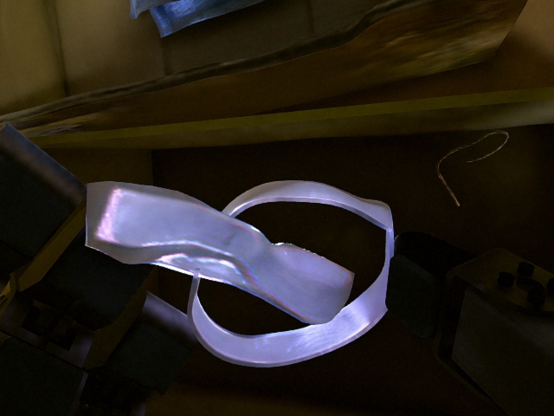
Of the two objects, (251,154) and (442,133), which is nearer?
(442,133)

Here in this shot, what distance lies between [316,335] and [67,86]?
19.6cm

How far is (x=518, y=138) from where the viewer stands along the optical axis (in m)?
0.178

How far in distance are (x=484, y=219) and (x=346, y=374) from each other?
0.096 meters

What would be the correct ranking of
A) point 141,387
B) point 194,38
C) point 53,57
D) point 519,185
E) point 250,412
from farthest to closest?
point 53,57 → point 194,38 → point 250,412 → point 519,185 → point 141,387

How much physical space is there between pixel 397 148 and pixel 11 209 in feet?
0.495

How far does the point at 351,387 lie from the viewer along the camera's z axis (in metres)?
0.211

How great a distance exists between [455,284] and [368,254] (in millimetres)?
81

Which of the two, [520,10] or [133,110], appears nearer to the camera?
[520,10]

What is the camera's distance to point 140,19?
0.753ft

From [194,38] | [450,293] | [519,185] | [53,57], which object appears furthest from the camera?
[53,57]

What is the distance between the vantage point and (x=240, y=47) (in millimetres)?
216

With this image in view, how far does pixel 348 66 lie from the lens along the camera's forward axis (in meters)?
0.156

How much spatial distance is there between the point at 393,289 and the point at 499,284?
3.5 centimetres

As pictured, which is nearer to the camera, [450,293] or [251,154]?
[450,293]

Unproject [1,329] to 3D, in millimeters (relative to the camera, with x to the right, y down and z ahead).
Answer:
(-70, 31, 112)

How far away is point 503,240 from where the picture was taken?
183 millimetres

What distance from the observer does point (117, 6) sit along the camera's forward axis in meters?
0.233

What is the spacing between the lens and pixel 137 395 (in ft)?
0.494

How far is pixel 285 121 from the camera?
127 millimetres

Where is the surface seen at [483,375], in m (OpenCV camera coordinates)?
(0.055, 0.045, 0.118)

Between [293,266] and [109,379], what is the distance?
0.229 ft

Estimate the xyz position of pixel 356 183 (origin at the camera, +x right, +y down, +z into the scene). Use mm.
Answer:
(37, -11, 204)
